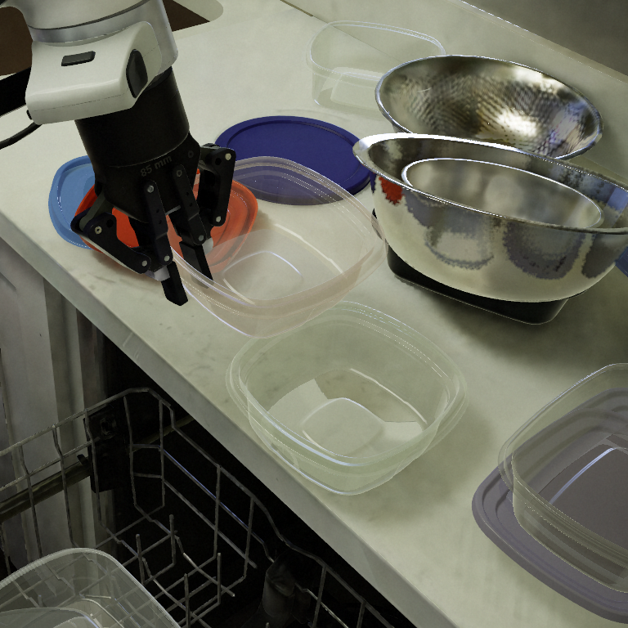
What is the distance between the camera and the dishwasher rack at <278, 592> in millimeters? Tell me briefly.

Its depth is about 1054 millimetres.

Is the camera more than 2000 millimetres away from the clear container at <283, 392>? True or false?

false

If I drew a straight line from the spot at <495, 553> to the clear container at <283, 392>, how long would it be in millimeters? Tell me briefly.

226 millimetres or so.

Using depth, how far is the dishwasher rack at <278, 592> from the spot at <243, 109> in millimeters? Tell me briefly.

My estimate is 588 millimetres.

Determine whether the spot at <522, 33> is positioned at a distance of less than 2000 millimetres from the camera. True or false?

true

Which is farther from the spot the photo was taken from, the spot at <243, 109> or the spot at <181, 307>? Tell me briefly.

The spot at <243, 109> is deeper.

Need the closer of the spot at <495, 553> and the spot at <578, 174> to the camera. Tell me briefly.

The spot at <495, 553> sits closer.

